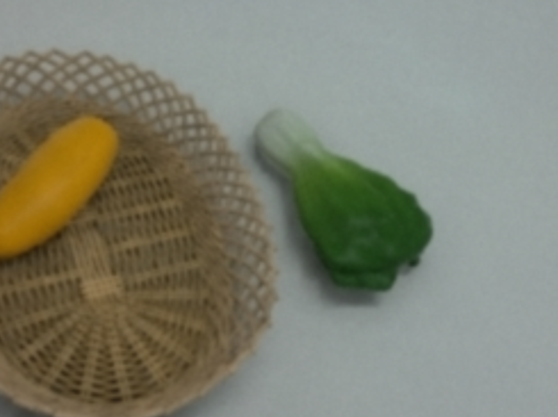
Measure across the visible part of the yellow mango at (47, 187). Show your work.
True size ≈ 5.0 cm
Edge pixels: (22, 166), (77, 212)
Apparent size = sqrt((77 - 22)^2 + (212 - 166)^2) = 72 px
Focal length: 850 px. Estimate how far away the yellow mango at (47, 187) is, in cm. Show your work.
Distance = focal length * true size / apparent size = 850 * 5.0 / 72 = 59.0 cm
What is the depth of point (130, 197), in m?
0.649
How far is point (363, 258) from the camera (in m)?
0.604
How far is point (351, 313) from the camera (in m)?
0.626
